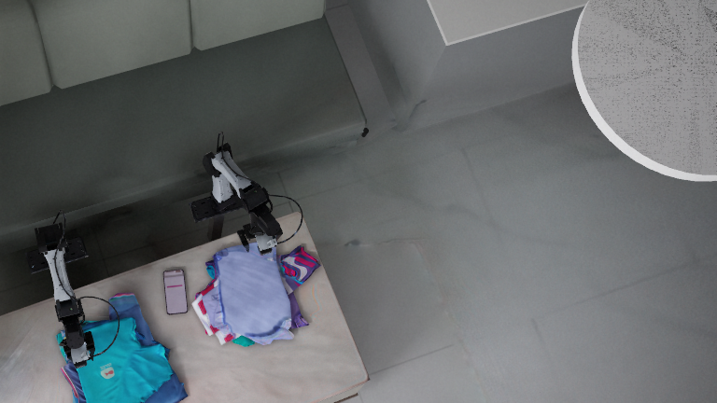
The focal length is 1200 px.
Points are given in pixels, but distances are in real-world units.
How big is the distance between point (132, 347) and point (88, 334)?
196mm

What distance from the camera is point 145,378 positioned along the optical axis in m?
4.239

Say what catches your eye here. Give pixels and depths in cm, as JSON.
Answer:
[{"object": "dark blue shirt", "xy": [124, 301], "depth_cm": 432.4}, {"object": "lilac shirt", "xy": [226, 311], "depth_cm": 437.4}, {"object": "phone", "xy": [171, 282], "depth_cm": 440.4}]

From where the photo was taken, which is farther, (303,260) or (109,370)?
(303,260)

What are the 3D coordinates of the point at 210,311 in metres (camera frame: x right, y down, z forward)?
(-0.539, 0.399, 4.370)

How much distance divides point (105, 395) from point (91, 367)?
0.112m

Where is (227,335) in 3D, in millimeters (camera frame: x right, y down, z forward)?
(-477, 487, 4364)

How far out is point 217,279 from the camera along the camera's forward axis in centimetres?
440.7

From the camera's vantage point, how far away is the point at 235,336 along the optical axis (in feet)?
14.323

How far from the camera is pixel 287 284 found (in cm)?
446.2

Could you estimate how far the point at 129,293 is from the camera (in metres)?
4.343

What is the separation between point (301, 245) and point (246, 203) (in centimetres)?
58.0

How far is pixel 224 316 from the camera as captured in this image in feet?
14.325

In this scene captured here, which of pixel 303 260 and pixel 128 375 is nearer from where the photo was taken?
pixel 128 375

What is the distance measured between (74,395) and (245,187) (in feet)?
3.218

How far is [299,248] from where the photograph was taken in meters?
4.521

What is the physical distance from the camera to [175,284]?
440.4cm
